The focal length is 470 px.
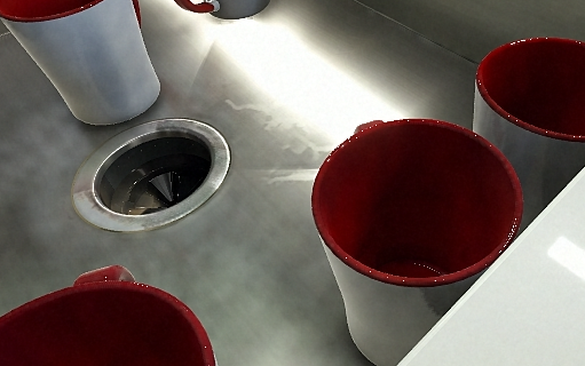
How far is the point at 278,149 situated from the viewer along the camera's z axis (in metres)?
0.394

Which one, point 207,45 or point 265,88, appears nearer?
point 265,88

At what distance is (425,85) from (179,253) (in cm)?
24.5

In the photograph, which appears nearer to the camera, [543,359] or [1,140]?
[543,359]

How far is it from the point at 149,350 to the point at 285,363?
8.8cm

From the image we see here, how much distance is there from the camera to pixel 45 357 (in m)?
0.202

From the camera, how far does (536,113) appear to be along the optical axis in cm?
28.1

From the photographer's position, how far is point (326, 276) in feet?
1.011

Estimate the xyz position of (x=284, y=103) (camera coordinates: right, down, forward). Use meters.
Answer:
(-0.004, -0.073, 0.428)

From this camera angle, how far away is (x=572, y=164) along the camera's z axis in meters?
0.208

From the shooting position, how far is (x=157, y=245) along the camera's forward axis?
0.352m

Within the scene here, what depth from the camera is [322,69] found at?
0.450 m

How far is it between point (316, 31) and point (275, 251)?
264 mm

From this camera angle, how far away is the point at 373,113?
399 mm

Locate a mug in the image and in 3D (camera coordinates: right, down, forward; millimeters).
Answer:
(78, 49), at (-152, -100, 374)

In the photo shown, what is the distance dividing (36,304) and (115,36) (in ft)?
0.826

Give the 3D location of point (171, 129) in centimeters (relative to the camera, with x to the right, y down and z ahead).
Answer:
(-9.9, -4.8, 43.0)
